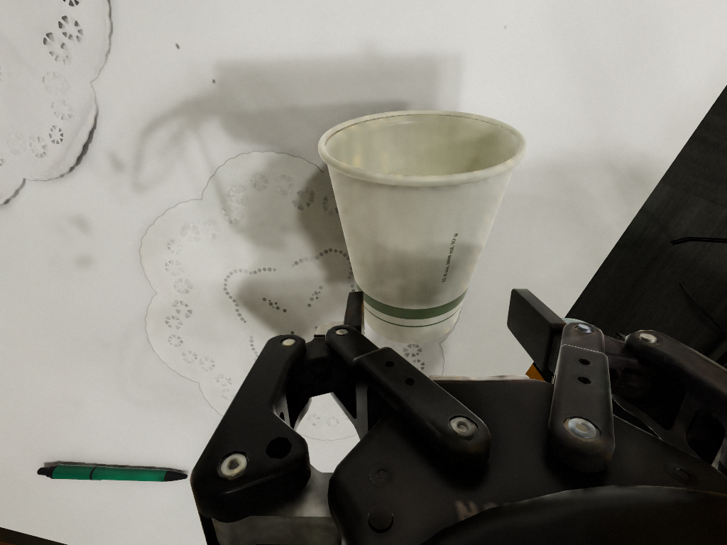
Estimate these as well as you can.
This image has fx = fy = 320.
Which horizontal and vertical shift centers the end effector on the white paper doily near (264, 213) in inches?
Translate 4.2 in to the left and 1.4 in up.
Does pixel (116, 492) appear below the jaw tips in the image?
Yes.
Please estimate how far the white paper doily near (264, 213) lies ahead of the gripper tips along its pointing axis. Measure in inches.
About 2.8 in along the axis.
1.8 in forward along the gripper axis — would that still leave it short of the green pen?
yes
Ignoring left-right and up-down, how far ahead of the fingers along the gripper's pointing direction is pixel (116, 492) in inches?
Roughly 2.9 in.
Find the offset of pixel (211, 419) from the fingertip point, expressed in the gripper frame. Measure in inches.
The move is 6.9 in to the left, 6.1 in down and 2.9 in forward.
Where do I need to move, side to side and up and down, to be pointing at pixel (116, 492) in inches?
I'd say 11.5 in to the left and 9.9 in down.
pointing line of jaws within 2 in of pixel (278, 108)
no
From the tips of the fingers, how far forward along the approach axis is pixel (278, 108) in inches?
Roughly 2.8 in.
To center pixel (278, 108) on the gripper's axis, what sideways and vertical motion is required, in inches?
The sideways and vertical offset from the gripper's axis to pixel (278, 108) is 3.6 in to the left and 4.0 in up.
